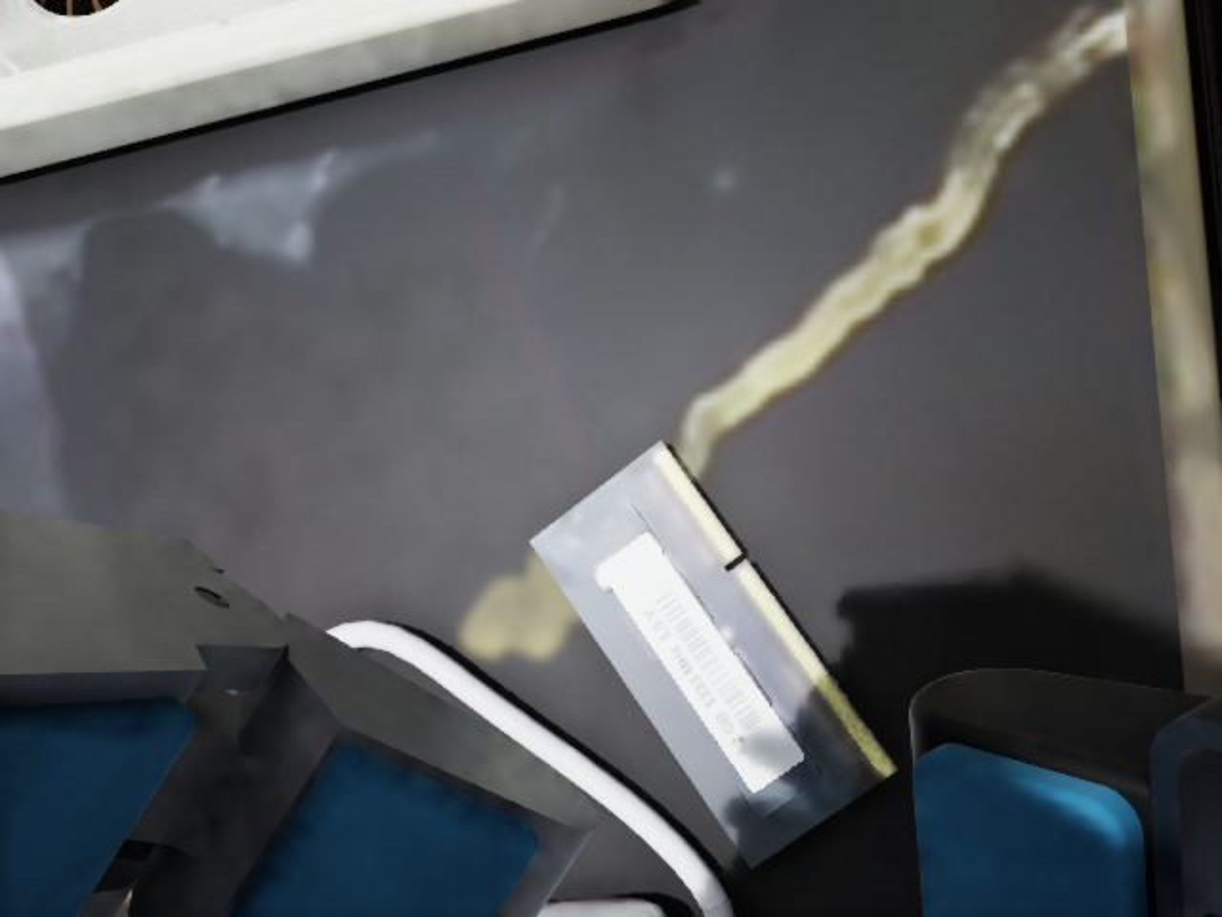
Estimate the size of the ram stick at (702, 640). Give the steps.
Physical size ≈ 6.7 cm
Edge pixels: (599, 489), (824, 819)
Apparent size = √((824 - 599)² + (819 - 489)²) = 399 px
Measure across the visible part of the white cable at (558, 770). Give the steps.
Physical size ≈ 8.1 cm
Edge pixels: (359, 620), (729, 898)
Apparent size = √((729 - 359)² + (898 - 620)²) = 463 px
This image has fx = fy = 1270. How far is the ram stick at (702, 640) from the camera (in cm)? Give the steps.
Depth = focal length × physical size / apparent size = 1270 × 6.7 / 399 = 21.3 cm
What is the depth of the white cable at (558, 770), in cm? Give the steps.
Depth = focal length × physical size / apparent size = 1270 × 8.1 / 463 = 22.2 cm
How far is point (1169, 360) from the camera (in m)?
0.201
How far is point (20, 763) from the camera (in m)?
0.069
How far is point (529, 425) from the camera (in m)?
0.231
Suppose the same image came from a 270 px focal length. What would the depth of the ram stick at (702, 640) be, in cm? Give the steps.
Depth = focal length × physical size / apparent size = 270 × 6.7 / 399 = 4.5 cm
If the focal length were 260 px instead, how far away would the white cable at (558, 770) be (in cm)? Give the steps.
Depth = focal length × physical size / apparent size = 260 × 8.1 / 463 = 4.5 cm
